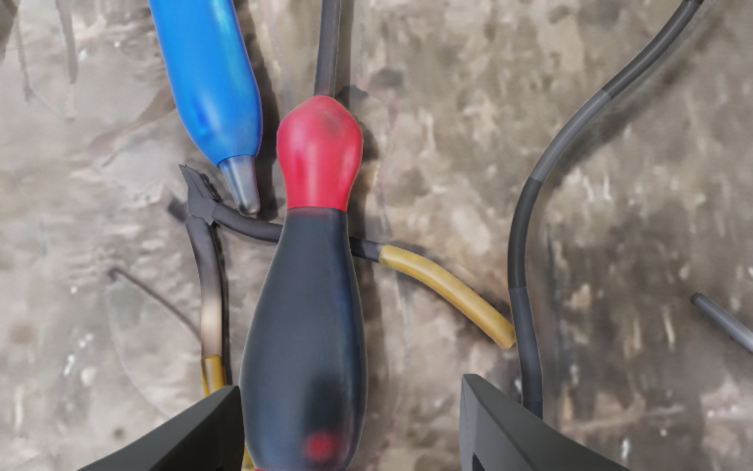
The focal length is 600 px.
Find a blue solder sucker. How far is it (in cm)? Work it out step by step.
Position in the image: (224, 96)
Endpoints: (178, 113), (259, 92)
Size in the image = sqrt((259 - 178)^2 + (113 - 92)^2) = 84 px
True size: about 2.6 cm
Depth = focal length * true size / size in the image = 600 * 2.6 / 84 = 18.6 cm
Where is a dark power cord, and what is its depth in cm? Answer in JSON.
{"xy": [659, 45], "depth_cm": 16.2}
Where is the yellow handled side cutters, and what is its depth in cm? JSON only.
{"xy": [199, 239], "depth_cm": 18.9}
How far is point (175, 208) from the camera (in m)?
0.197
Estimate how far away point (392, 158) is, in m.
0.199
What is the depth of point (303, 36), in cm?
20.9
